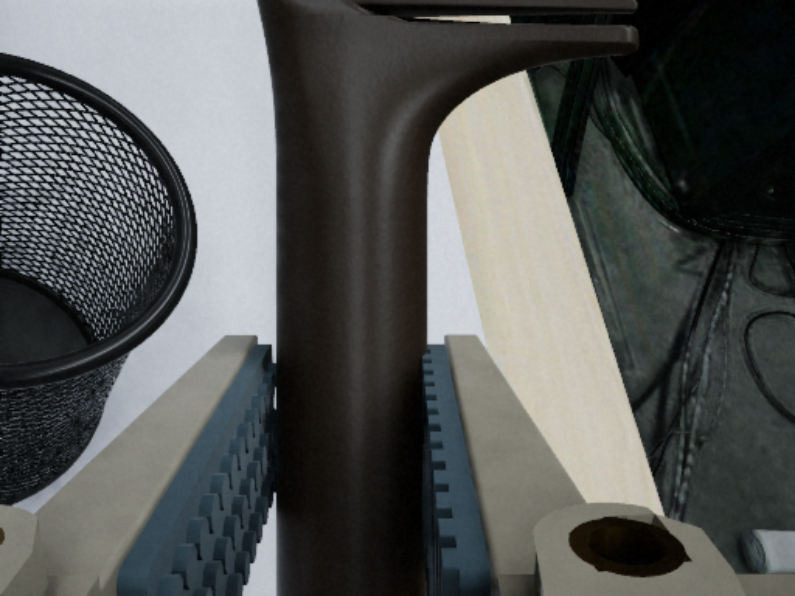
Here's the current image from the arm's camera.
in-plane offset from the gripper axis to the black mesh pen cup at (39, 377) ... left 66mm, then down 15mm
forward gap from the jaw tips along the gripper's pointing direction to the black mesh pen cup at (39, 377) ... 62mm
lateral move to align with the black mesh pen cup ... left 66mm
